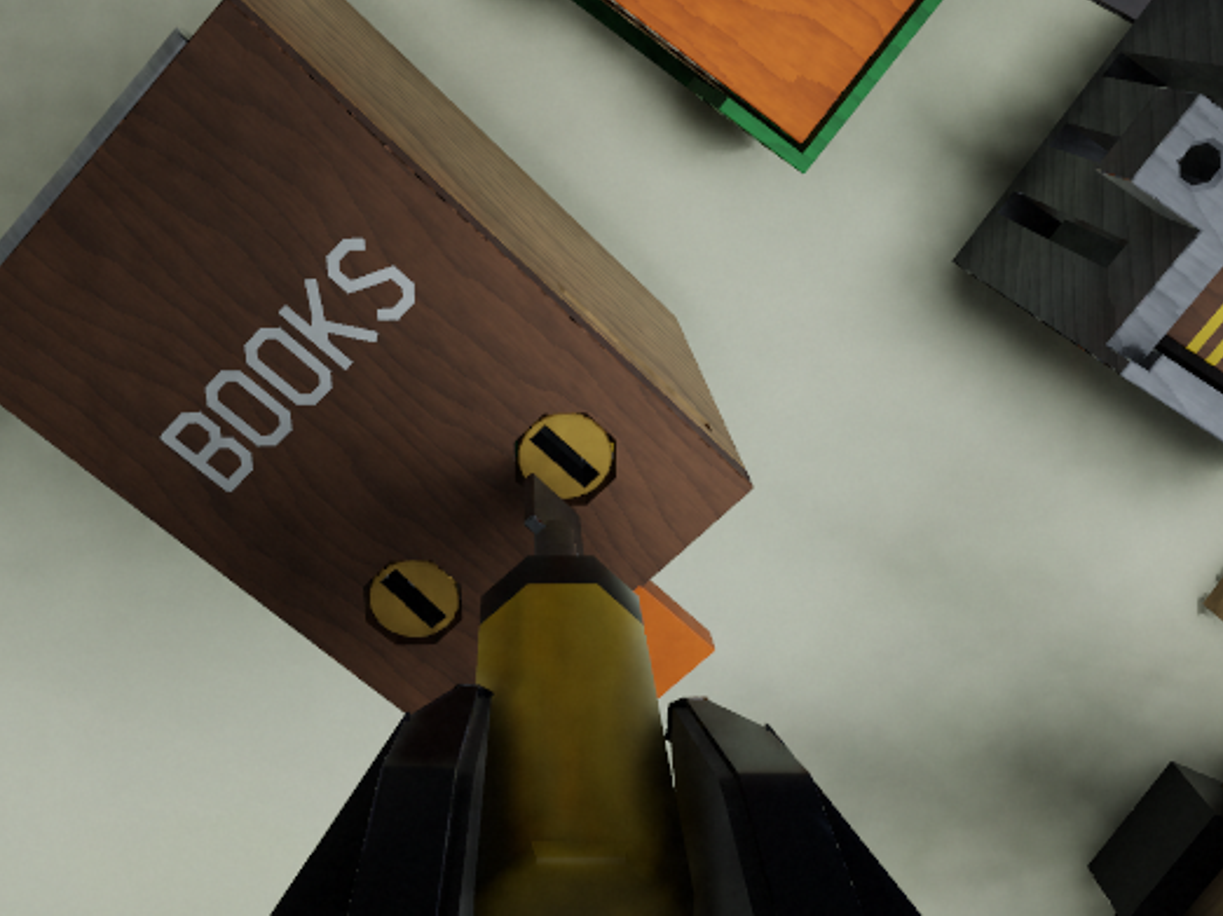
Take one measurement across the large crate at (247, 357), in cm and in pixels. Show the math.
Real size: about 13.5 cm
Edges: (88, 133), (714, 651)
Size in the image = sqrt((714 - 88)^2 + (651 - 133)^2) = 813 px
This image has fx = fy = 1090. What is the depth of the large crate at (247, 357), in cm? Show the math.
Depth = focal length * real size / size in the image = 1090 * 13.5 / 813 = 18.1 cm
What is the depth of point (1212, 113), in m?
0.19
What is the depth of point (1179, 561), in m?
0.30
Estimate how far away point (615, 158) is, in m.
0.26
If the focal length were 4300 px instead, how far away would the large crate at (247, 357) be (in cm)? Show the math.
Depth = focal length * real size / size in the image = 4300 * 13.5 / 813 = 71.4 cm
